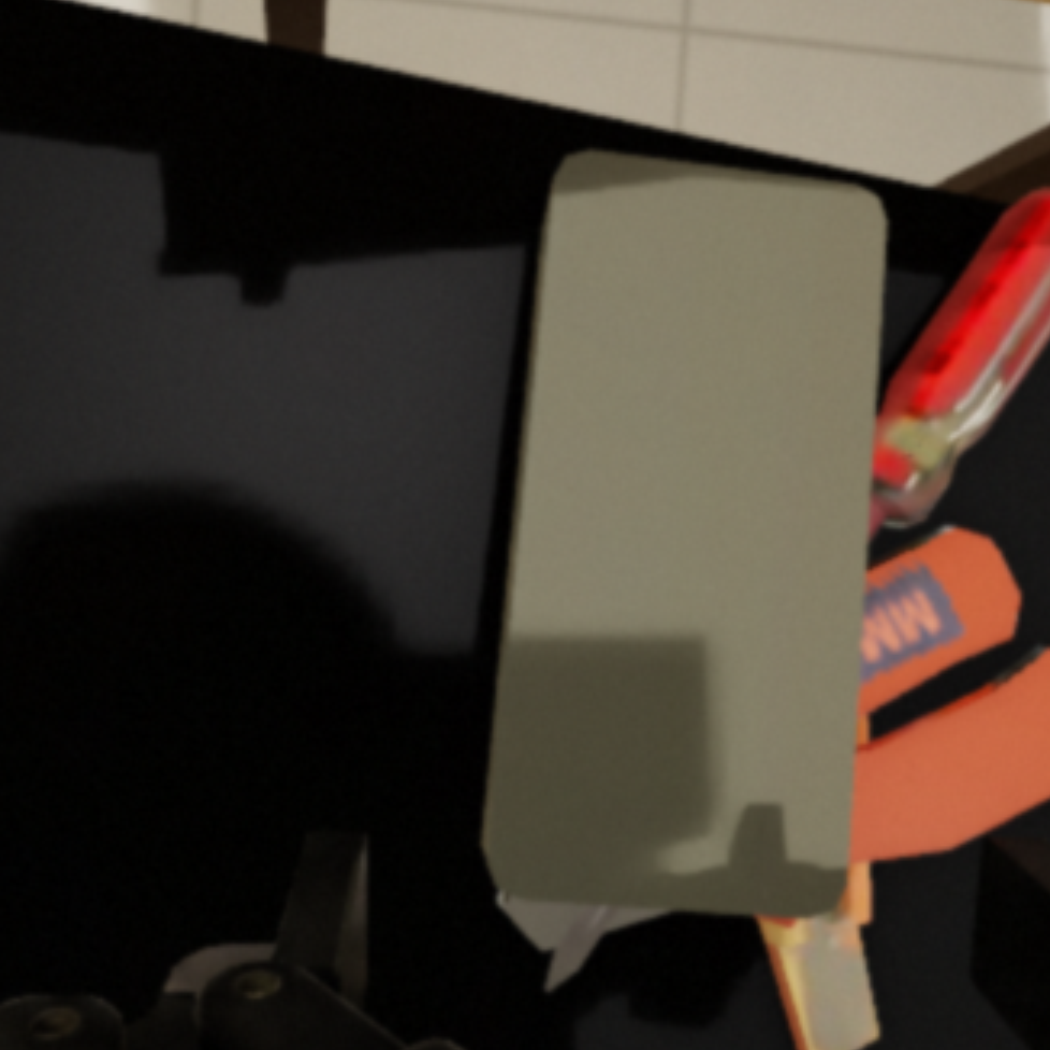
Edge to edge, how wide is the grey rectangular box seen at (745, 681)?
(A) 13 centimeters
(B) 3 centimeters
(C) 8 centimeters
(D) 5 centimeters
Answer:
C
Based on this photo, what's the distance between the orange handled pliers seen at (954, 781) and the cutters seen at (819, 990)?
(A) 4 centimeters
(B) 7 centimeters
Answer:
B
What's the length of the vector from the grey rectangular box seen at (745, 681) to the red handled screwdriver seen at (1038, 291)?
(A) 26 centimeters
(B) 13 centimeters
(C) 3 centimeters
(D) 6 centimeters
Answer:
B
